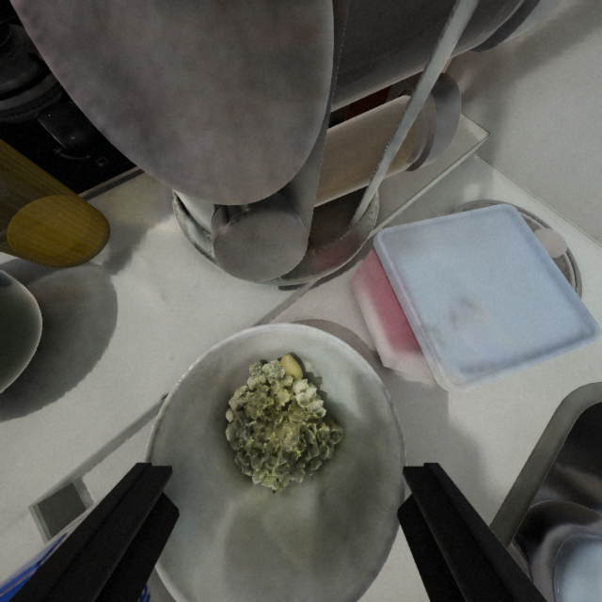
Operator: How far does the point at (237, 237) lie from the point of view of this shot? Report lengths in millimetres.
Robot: 76 millimetres
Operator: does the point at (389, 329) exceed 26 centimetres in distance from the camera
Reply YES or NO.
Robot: NO
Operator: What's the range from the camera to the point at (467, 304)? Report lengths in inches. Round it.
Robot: 4 inches
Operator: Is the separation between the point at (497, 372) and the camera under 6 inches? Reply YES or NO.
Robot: YES
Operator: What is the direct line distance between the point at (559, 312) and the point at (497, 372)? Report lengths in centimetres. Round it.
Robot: 6 centimetres
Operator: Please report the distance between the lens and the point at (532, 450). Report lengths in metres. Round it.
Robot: 0.16 metres
